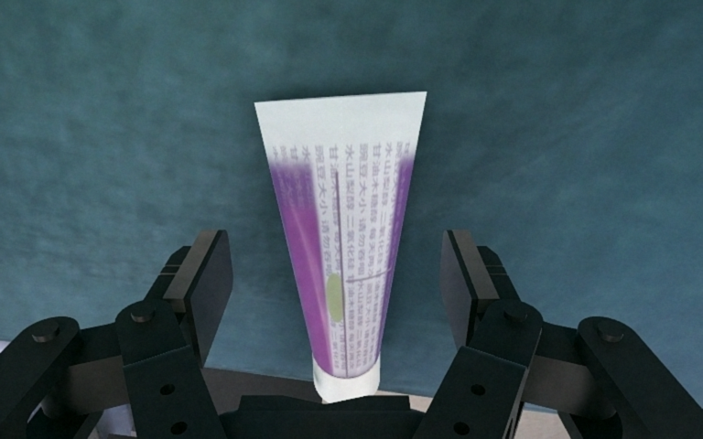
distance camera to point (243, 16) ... 5.7 in
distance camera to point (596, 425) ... 4.3 in
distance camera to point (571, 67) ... 6.2 in
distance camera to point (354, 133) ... 6.3 in
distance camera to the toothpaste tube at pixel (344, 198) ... 6.8 in
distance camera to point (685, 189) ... 7.6 in
